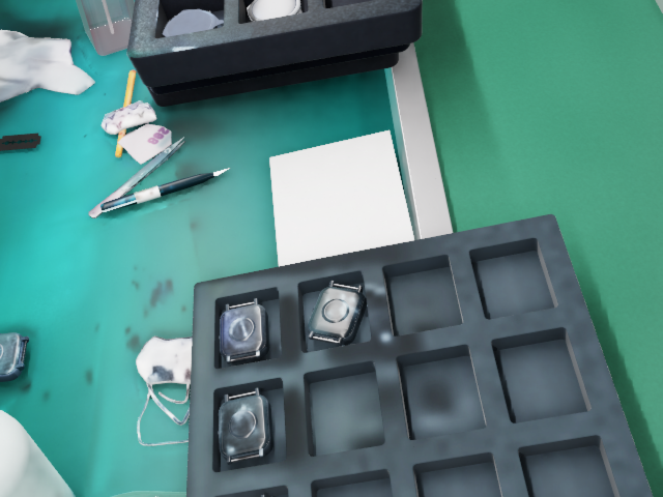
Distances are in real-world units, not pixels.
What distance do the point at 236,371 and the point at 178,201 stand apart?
8.80 inches

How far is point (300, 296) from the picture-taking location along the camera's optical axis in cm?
62.1

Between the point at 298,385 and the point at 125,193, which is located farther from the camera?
the point at 125,193

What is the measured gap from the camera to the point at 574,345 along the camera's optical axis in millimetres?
534

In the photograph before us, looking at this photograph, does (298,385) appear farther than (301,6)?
No

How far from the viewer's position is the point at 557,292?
22.10 inches

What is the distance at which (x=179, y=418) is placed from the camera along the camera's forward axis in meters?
0.595

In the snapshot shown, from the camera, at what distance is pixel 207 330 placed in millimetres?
607

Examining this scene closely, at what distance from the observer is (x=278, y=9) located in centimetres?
71.6

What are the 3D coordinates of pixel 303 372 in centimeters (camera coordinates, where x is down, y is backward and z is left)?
(9.3, -56.6, 2.1)

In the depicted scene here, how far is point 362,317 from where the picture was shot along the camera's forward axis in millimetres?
600

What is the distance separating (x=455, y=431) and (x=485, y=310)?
10.2cm

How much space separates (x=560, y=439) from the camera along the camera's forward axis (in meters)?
0.496

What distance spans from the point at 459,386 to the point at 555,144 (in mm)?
313

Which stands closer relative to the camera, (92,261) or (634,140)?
(92,261)

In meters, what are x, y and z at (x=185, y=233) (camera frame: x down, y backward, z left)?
(-0.014, -0.711, 0.137)

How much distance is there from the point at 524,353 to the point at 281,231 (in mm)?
250
